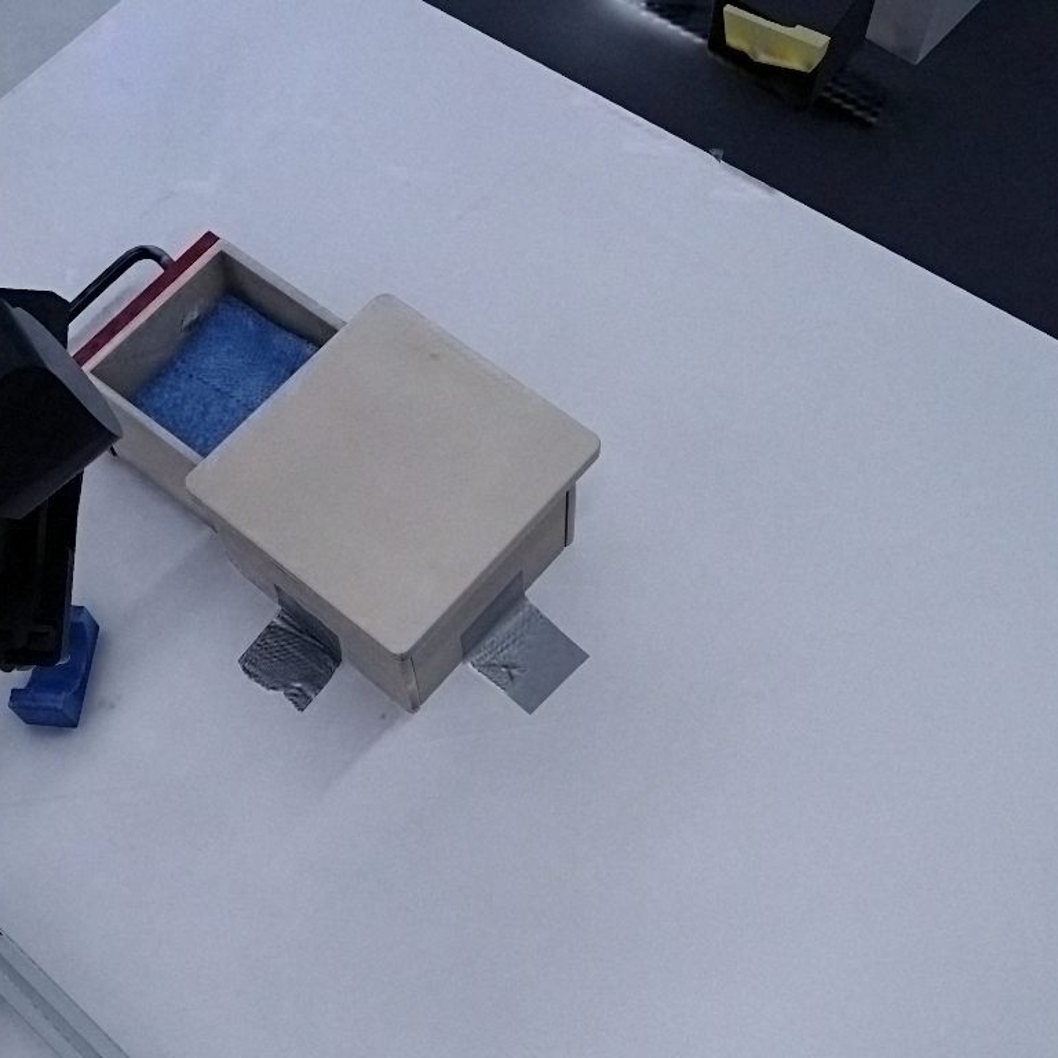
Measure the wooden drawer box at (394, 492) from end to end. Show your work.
True size ≈ 15.6 cm
Endpoints: (296, 600), (505, 372)
Size in the image = √((505 − 296)² + (600 − 372)²) = 309 px
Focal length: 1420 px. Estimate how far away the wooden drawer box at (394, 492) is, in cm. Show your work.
Depth = focal length × true size / size in the image = 1420 × 15.6 / 309 = 71.7 cm
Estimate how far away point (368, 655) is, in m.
0.71
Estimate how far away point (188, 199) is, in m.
0.92
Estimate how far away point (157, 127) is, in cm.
94.9
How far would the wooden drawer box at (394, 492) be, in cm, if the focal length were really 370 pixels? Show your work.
Depth = focal length × true size / size in the image = 370 × 15.6 / 309 = 18.7 cm
